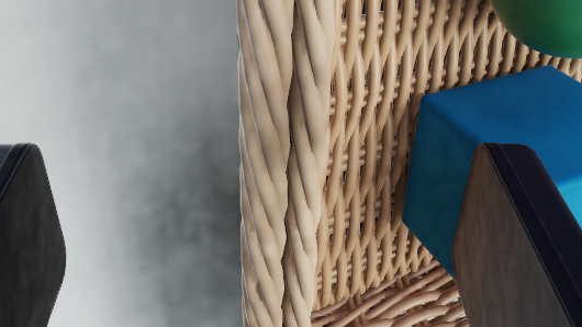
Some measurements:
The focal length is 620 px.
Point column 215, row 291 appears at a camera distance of 8.1 in.
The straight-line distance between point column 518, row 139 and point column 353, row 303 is 3.7 in.
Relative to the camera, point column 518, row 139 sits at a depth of 6.5 in.
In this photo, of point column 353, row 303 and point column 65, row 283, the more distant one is point column 353, row 303.
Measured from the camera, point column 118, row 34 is 5.6 in away.
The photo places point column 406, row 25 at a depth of 6.6 in.
